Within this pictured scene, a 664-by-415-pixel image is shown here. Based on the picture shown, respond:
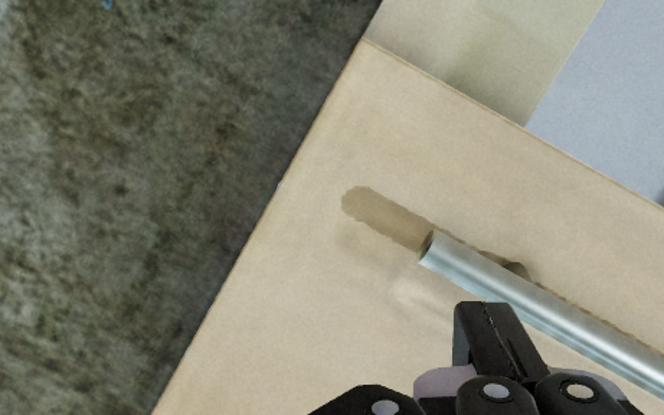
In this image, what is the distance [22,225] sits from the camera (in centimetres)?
60.2

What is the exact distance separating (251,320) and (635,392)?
141 mm

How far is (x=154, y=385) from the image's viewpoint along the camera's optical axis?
63.0cm

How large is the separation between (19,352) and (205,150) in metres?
0.236

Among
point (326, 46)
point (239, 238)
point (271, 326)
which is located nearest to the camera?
point (271, 326)

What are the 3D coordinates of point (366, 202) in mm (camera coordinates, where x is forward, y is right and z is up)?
(271, 12, 2)

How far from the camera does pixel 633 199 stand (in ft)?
0.867

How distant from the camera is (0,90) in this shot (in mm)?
575

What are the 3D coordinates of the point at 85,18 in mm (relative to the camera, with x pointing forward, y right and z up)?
(557, -181, 139)

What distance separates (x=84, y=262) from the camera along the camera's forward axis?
60.7cm

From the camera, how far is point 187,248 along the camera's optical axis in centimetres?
59.7

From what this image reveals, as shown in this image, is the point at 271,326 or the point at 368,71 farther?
the point at 271,326

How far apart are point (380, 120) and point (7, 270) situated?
45.3 cm

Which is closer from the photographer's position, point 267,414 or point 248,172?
point 267,414

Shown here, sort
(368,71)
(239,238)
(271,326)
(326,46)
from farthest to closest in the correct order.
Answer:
(239,238), (326,46), (271,326), (368,71)

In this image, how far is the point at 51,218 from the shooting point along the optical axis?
59.9 centimetres

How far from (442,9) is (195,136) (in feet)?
1.099

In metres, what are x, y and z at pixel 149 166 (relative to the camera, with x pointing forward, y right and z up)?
(0.583, -0.140, 0.031)

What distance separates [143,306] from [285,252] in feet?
1.199

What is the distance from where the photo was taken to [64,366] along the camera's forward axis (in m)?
0.631

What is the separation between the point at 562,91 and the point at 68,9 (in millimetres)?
362

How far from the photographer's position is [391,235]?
274mm

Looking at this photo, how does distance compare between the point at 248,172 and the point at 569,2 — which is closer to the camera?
the point at 569,2
